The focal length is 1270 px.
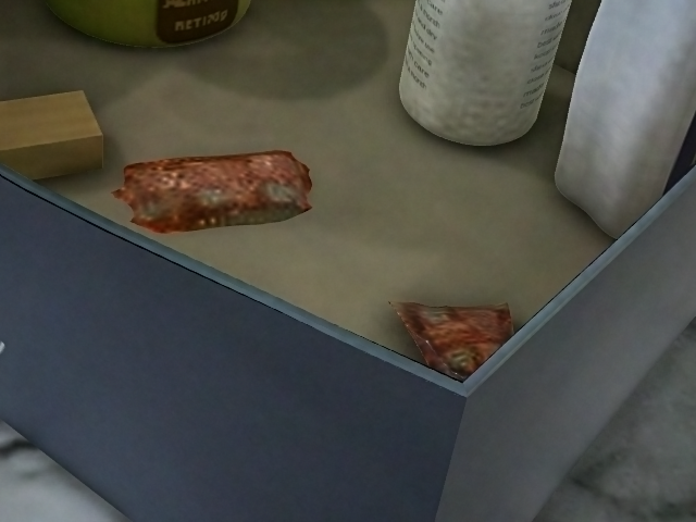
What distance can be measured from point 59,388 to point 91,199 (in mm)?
118

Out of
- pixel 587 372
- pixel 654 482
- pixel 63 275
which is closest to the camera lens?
pixel 63 275

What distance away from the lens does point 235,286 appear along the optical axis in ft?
0.773

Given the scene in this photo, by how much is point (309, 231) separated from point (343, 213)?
15mm

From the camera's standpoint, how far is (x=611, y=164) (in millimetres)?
414

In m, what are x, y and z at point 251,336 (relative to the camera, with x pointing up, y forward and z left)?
(-0.014, 0.242, 0.018)

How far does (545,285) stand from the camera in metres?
0.413

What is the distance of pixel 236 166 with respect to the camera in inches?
16.87

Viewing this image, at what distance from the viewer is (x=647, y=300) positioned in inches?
12.30

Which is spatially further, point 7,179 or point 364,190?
point 364,190

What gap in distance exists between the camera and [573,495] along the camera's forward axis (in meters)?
0.358

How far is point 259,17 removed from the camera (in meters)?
0.502

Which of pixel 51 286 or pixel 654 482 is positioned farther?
pixel 654 482

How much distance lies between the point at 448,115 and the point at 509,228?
0.050 metres

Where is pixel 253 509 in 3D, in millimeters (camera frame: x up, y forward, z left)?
(-56, 284, 21)

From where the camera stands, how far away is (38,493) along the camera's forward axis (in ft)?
1.098

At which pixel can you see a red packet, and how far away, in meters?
(232, 191), 0.419 meters
